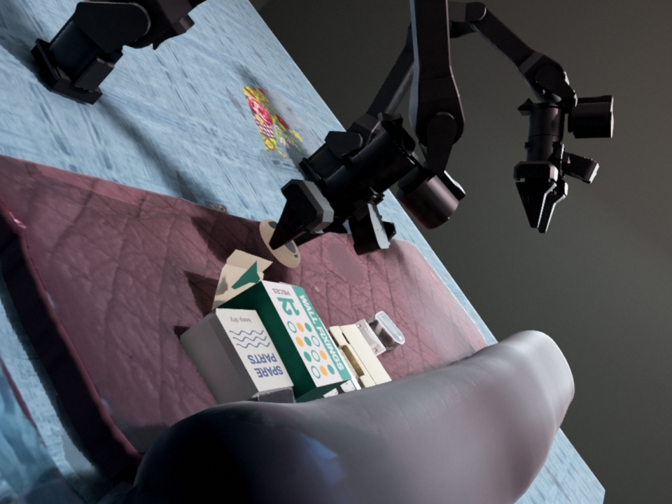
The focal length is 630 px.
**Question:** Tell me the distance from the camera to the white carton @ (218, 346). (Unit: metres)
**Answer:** 0.52

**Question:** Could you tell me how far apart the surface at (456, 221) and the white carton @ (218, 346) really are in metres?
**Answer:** 2.30

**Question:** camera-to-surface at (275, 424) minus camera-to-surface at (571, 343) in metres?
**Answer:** -2.16

